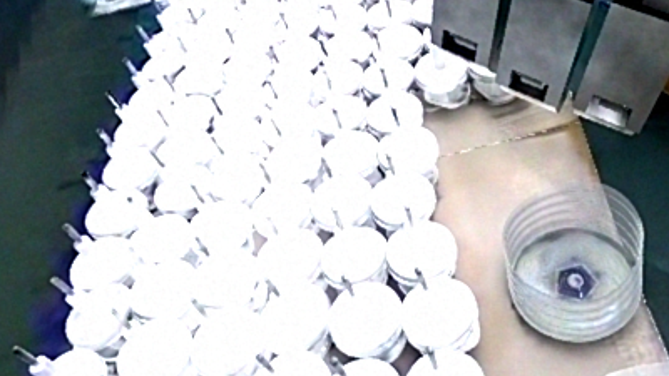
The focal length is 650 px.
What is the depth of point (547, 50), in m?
0.274
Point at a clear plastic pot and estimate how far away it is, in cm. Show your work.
Position in the image: (592, 243)
Opposite edges: (572, 182), (572, 342)
Apparent size = 342 - 182 = 160 px
Actual size: about 7.3 cm
Distance = focal length * actual size / apparent size = 650 * 7.3 / 160 = 29.7 cm
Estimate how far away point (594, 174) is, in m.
0.371
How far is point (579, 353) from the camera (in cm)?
30.0
